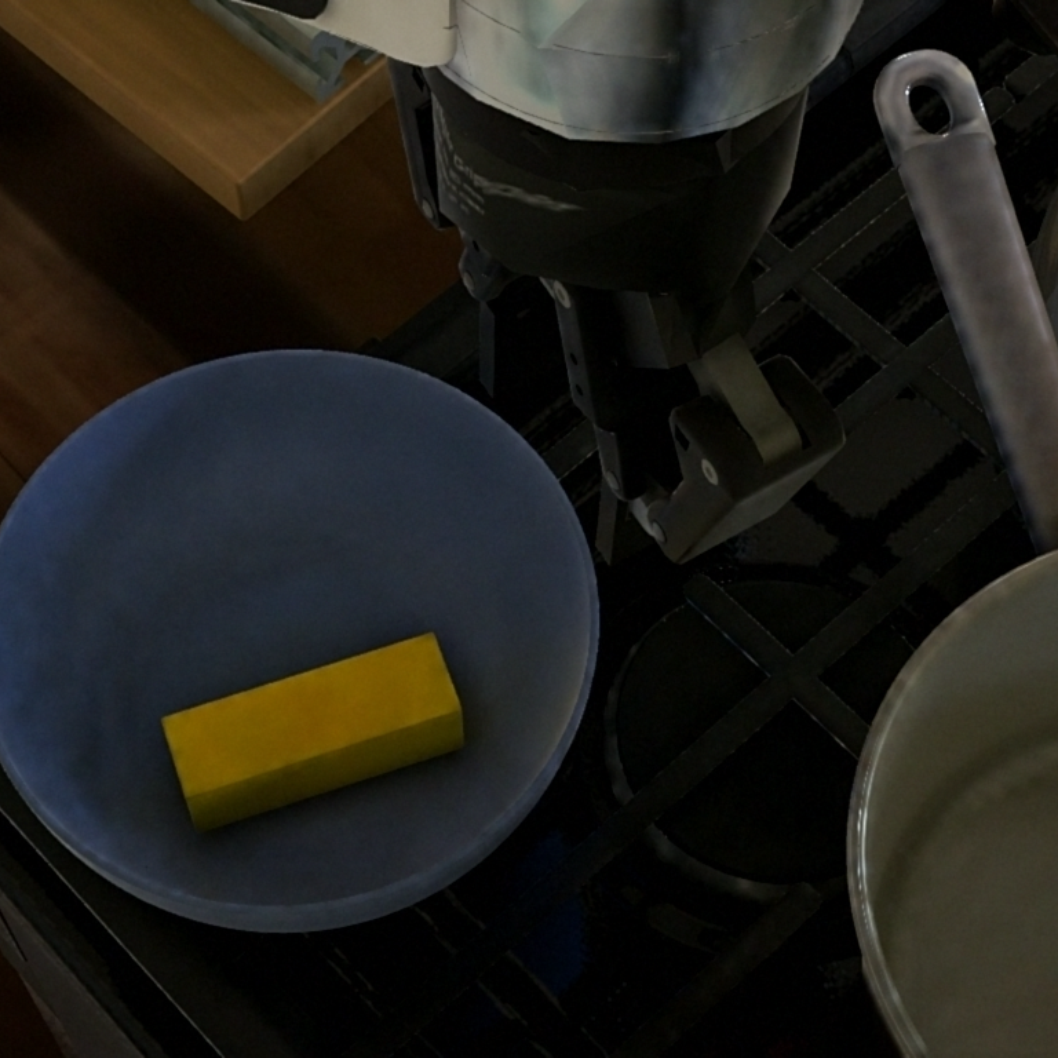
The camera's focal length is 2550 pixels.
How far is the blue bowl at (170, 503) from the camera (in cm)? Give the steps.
Actual size ≈ 17.0 cm
Opposite edges: (72, 852), (504, 420)
Apparent size = √((504 − 72)² + (852 − 420)²) = 611 px
Distance = focal length × actual size ÷ apparent size = 2550 × 17.0 ÷ 611 = 70.9 cm
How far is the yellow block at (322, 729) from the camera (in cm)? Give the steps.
Actual size ≈ 8.1 cm
Opposite edges: (179, 775), (454, 688)
Apparent size = √((454 − 179)² + (775 − 688)²) = 288 px
Distance = focal length × actual size ÷ apparent size = 2550 × 8.1 ÷ 288 = 71.7 cm
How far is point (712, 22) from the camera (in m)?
0.402
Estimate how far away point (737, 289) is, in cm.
49.5
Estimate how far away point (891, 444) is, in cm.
86.3
